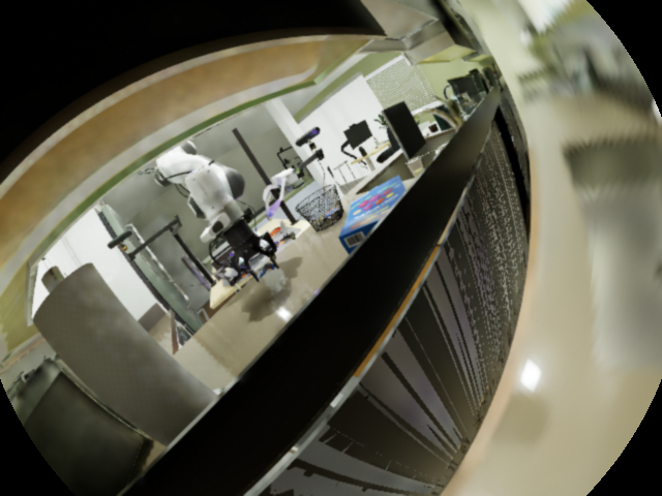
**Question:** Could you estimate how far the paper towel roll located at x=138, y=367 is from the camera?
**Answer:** 8.2 in.

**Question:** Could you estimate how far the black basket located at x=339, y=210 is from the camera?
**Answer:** 33.5 in.

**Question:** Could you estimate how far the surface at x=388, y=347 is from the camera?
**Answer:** 14.0 in.

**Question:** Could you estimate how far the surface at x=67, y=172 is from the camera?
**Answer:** 7.7 in.

